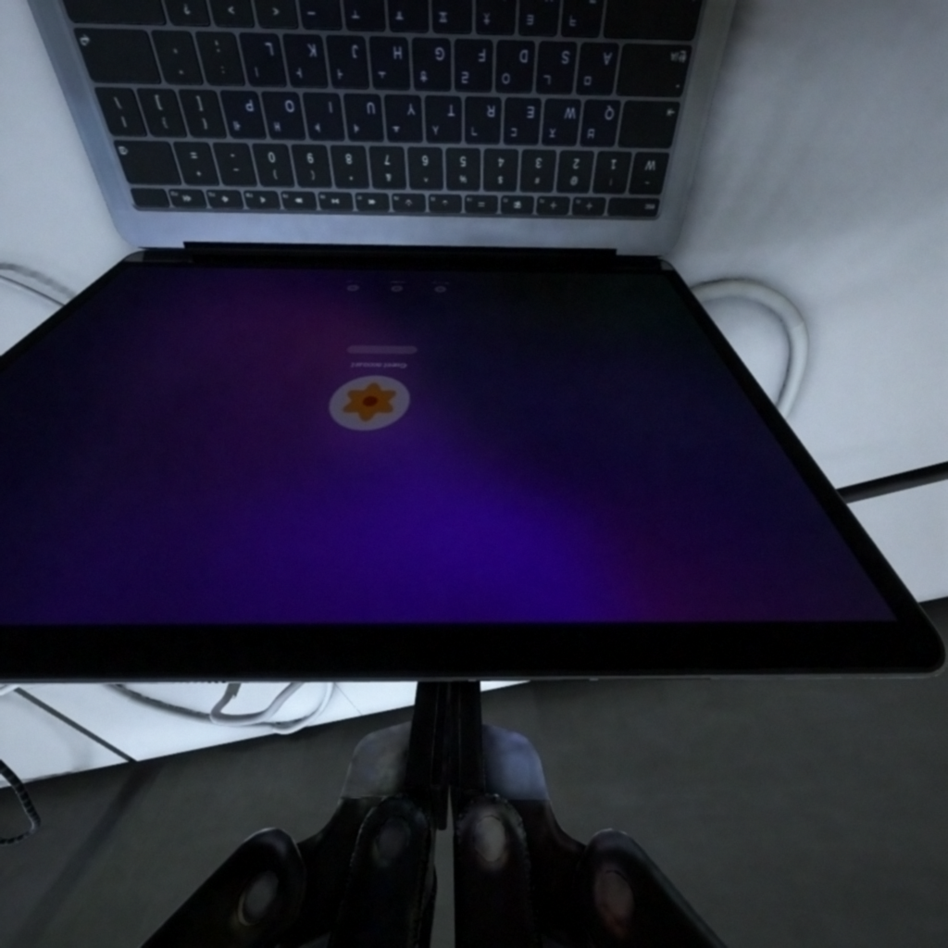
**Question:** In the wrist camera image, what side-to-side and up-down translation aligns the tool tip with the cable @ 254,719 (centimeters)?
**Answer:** Shift it 8.1 cm left and 5.9 cm down.

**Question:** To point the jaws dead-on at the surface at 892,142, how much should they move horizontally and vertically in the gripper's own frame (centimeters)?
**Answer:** Move 22.5 cm right and 16.0 cm up.

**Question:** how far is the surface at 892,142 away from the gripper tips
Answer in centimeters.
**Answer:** I estimate 32.9 cm.

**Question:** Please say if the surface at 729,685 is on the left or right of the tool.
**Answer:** Confirmed: right.

